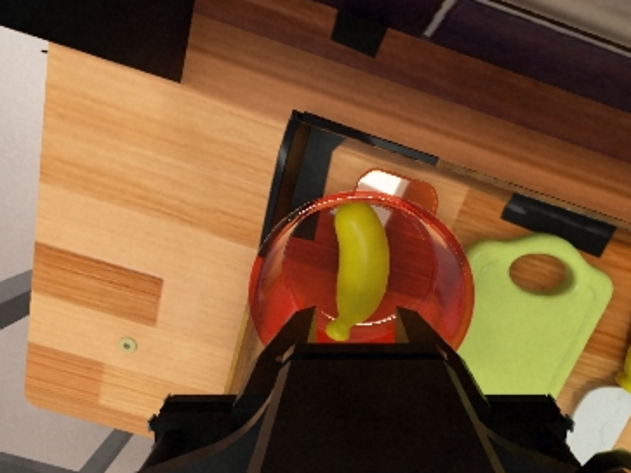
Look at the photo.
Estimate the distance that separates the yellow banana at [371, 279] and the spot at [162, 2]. 0.134 meters
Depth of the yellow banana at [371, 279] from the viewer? 0.148 meters
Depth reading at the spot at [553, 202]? 0.133 meters
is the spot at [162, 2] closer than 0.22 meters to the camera yes
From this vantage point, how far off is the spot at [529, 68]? 0.130 meters
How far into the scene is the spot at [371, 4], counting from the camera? 0.126 meters
